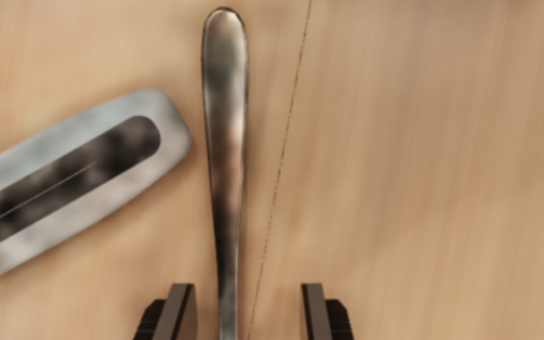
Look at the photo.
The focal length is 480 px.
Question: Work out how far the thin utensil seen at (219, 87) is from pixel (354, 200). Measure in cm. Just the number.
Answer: 6.4

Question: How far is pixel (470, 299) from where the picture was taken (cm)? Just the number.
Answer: 18.0

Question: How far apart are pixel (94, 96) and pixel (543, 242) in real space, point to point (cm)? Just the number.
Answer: 17.4

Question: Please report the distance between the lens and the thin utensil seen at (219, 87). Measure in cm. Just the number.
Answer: 17.0

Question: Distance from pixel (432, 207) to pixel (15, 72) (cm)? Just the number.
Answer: 15.9

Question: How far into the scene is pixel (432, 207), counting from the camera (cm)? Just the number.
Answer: 17.8

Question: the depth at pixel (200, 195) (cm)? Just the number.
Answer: 17.6

